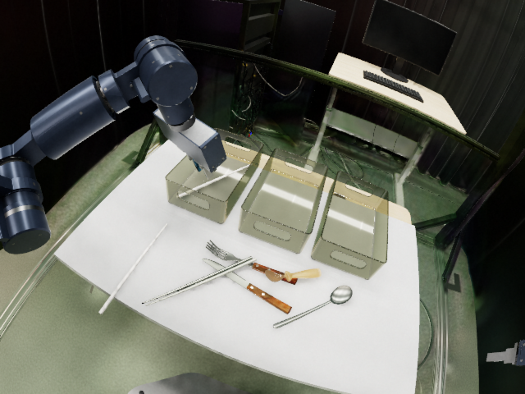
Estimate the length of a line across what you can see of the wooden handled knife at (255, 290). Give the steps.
True size ≈ 14.4 cm
Opposite edges: (227, 273), (290, 311)
Apparent size = √((290 − 227)² + (311 − 273)²) = 74 px
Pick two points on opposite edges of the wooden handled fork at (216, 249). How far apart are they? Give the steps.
True size ≈ 6.4 cm
Opposite edges: (207, 244), (233, 260)
Apparent size = √((233 − 207)² + (260 − 244)²) = 31 px
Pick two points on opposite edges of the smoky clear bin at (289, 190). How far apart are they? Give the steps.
True size ≈ 15.9 cm
Opposite edges: (252, 187), (317, 212)
Apparent size = √((317 − 252)² + (212 − 187)²) = 70 px
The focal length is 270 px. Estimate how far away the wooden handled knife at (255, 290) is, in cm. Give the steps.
Depth = focal length × true size ÷ apparent size = 270 × 14.4 ÷ 74 = 52.5 cm
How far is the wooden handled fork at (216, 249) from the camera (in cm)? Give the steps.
Depth = focal length × true size ÷ apparent size = 270 × 6.4 ÷ 31 = 55.7 cm
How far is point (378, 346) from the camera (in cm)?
45.1
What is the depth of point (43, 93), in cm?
94.6
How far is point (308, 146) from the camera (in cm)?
208.3
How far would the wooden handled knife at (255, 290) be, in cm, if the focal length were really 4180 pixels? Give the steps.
Depth = focal length × true size ÷ apparent size = 4180 × 14.4 ÷ 74 = 813.4 cm
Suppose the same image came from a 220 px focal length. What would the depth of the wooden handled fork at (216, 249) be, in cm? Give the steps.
Depth = focal length × true size ÷ apparent size = 220 × 6.4 ÷ 31 = 45.4 cm
